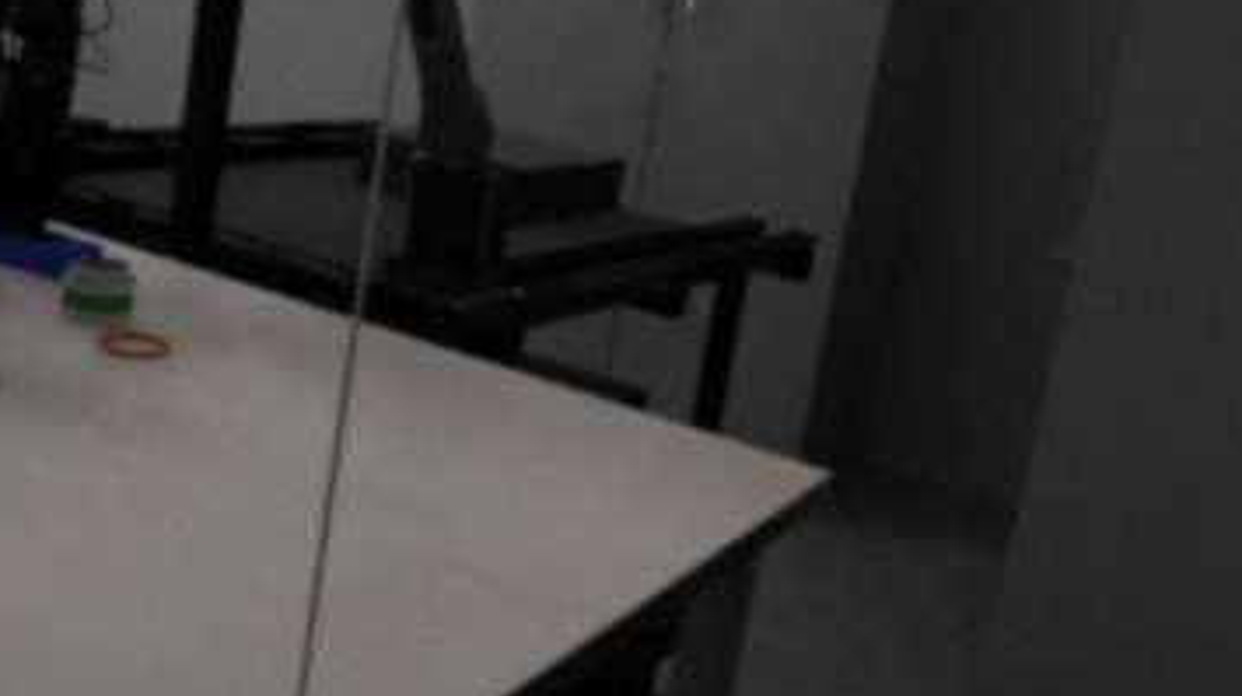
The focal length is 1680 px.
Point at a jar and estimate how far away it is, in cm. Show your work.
Position in the image: (92, 302)
Endpoints: (63, 288), (132, 295)
Span in the image = sqrt((132 - 63)**2 + (295 - 288)**2) = 69 px
Real span ~ 5.0 cm
Depth = focal length * real span / span in the image = 1680 * 5.0 / 69 = 121.7 cm
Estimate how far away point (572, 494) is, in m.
1.100
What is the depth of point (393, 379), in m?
1.279
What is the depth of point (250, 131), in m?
2.159
